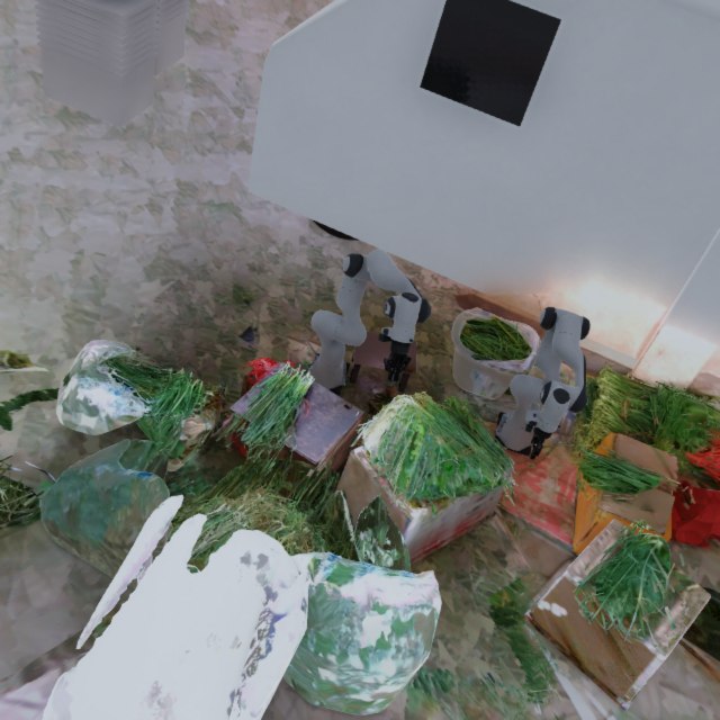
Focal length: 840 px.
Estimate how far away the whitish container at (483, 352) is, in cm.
389.3
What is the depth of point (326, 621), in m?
2.627
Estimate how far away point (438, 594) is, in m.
2.713
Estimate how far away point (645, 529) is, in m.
3.386
